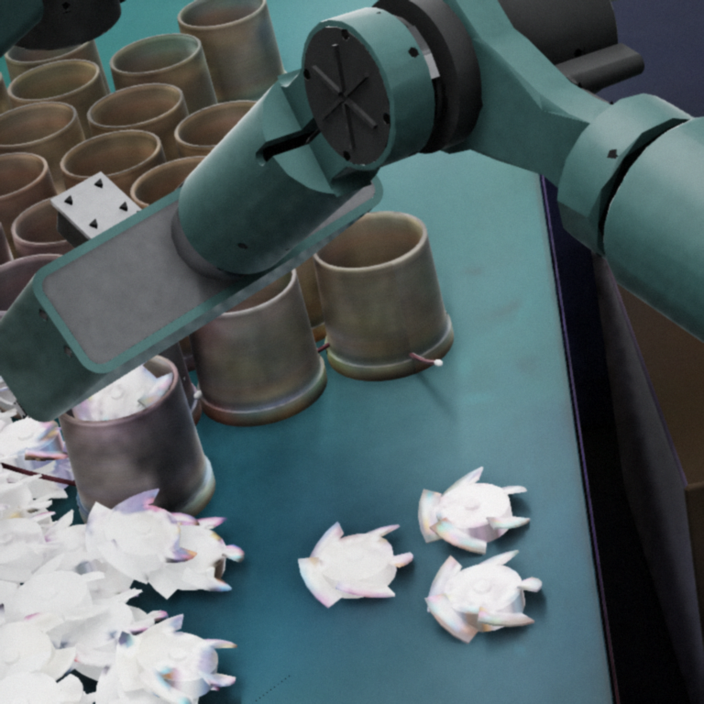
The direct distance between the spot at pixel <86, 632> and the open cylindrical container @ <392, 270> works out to 24.2 cm.
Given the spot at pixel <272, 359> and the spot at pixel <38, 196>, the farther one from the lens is the spot at pixel <38, 196>.
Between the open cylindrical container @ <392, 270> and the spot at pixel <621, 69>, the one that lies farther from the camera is the open cylindrical container @ <392, 270>.
